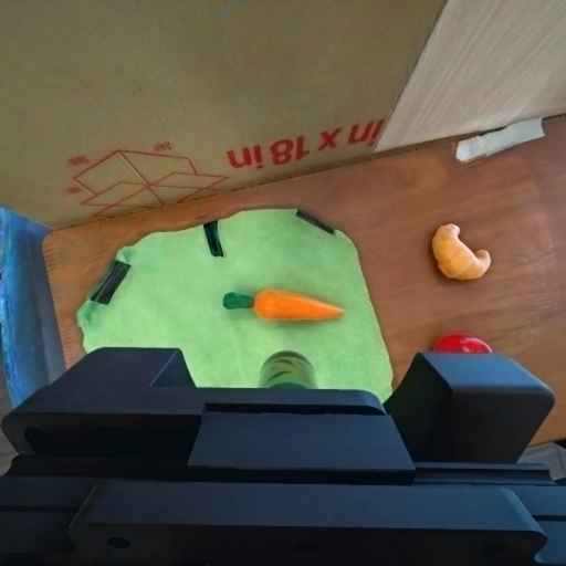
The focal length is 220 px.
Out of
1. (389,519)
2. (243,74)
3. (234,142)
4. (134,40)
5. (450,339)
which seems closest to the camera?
(389,519)

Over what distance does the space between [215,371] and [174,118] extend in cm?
22.3

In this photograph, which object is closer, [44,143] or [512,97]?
[44,143]

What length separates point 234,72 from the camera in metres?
0.143

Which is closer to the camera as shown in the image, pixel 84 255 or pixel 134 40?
pixel 134 40

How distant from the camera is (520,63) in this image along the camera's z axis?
182 mm

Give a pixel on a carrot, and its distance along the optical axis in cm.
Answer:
(269, 305), 20.9 cm

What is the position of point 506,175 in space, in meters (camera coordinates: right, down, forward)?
(0.252, -0.121, 0.253)

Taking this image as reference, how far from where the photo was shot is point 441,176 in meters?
0.252

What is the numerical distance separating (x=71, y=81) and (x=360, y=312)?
27.5 centimetres

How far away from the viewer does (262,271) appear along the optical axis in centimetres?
24.1

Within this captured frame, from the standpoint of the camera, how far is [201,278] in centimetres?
24.0

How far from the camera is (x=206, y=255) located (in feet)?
0.791

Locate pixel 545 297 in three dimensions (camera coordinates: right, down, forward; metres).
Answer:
(0.287, 0.016, 0.246)

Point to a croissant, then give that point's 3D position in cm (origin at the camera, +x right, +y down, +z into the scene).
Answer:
(462, 260), at (17.7, -2.2, 22.1)

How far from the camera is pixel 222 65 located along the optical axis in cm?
13.8

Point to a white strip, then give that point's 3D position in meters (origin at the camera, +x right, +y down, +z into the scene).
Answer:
[471,147], at (0.212, -0.152, 0.253)

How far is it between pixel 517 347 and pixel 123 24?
0.408 m

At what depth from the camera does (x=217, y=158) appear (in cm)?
20.5

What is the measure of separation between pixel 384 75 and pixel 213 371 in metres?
0.295
